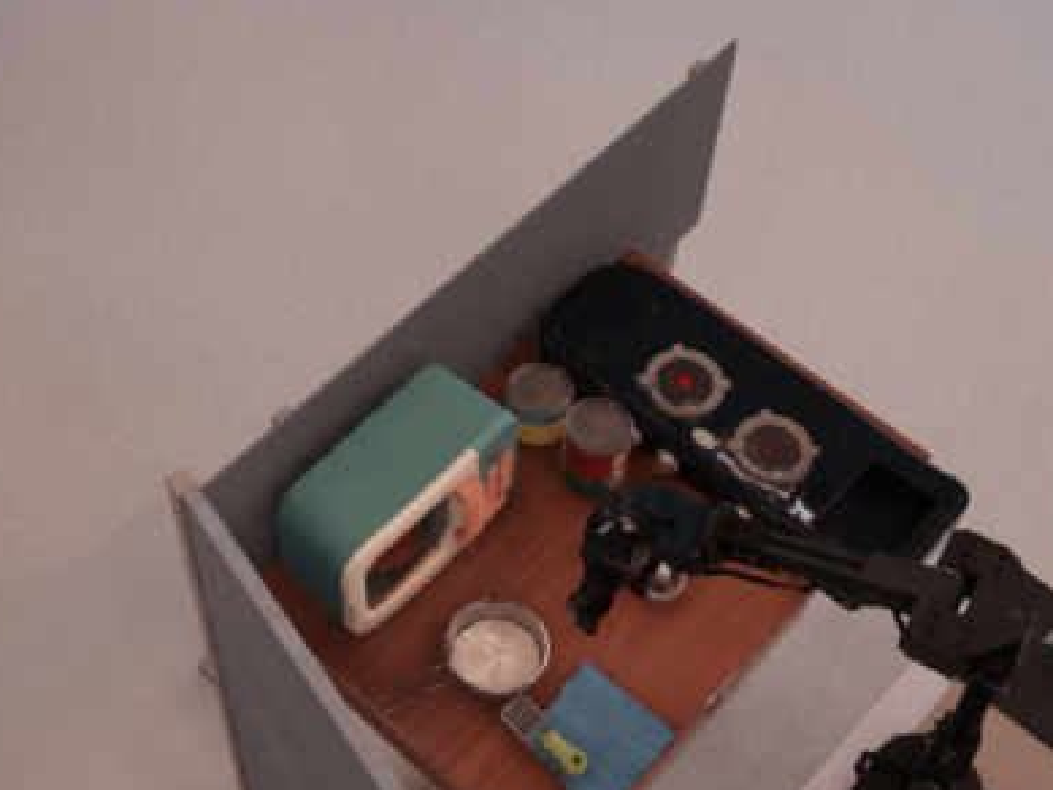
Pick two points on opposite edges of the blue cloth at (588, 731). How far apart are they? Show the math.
Actual size ≈ 9.9 cm
Opposite edges: (555, 701), (637, 776)
Size in the image = √((637 − 555)² + (776 − 701)²) = 111 px
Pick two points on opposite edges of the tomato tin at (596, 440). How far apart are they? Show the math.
Actual size ≈ 9.9 cm
Opposite edges: (589, 494), (603, 397)
Size in the image = √((603 − 589)² + (494 − 397)²) = 98 px
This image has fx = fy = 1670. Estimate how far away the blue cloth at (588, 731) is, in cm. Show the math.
Depth = focal length × actual size / size in the image = 1670 × 9.9 / 111 = 148.9 cm
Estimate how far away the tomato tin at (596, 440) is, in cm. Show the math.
Depth = focal length × actual size / size in the image = 1670 × 9.9 / 98 = 168.7 cm
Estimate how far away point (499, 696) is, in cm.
152.7
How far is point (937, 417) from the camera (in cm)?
257.0
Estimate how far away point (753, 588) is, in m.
1.61
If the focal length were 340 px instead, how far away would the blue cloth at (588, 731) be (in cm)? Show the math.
Depth = focal length × actual size / size in the image = 340 × 9.9 / 111 = 30.3 cm
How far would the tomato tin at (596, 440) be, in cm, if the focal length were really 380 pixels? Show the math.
Depth = focal length × actual size / size in the image = 380 × 9.9 / 98 = 38.4 cm
